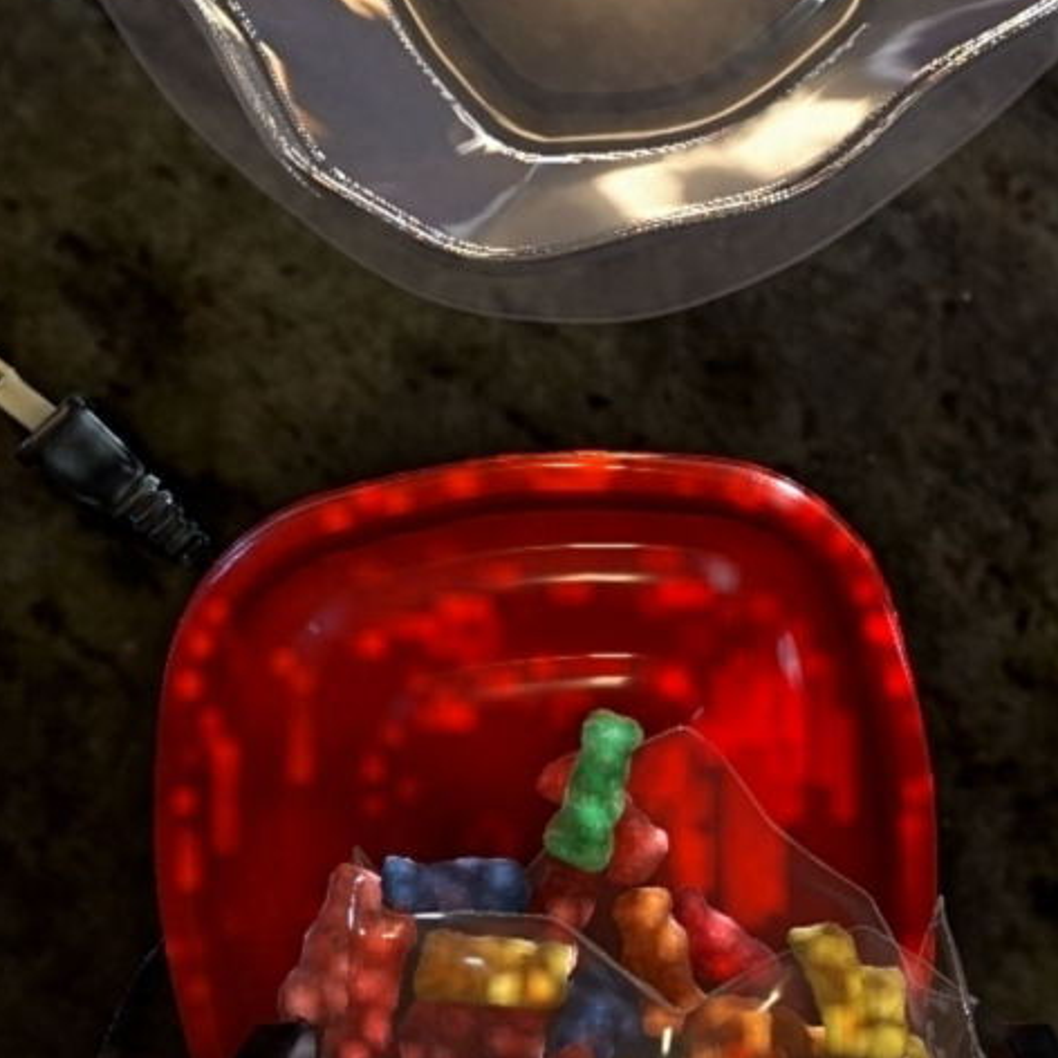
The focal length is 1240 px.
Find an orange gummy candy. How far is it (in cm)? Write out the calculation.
Location: (646, 933)
Edges: (621, 959), (687, 940)
Size in the image = sqrt((687 - 621)^2 + (959 - 940)^2) = 69 px
True size: about 1.3 cm
Distance = focal length * true size / size in the image = 1240 * 1.3 / 69 = 23.4 cm
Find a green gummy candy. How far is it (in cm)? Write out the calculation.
Location: (577, 846)
Edges: (571, 863), (620, 716)
Size in the image = sqrt((620 - 571)^2 + (863 - 716)^2) = 155 px
True size: about 2.9 cm
Distance = focal length * true size / size in the image = 1240 * 2.9 / 155 = 23.2 cm
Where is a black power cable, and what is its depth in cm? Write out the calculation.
Location: (99, 483)
Edges: (71, 494), (110, 432)
Size in the image = sqrt((110 - 71)^2 + (494 - 432)^2) = 73 px
True size: about 1.4 cm
Distance = focal length * true size / size in the image = 1240 * 1.4 / 73 = 23.8 cm
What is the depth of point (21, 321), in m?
0.263
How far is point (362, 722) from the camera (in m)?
0.256
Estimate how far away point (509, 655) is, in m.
0.258
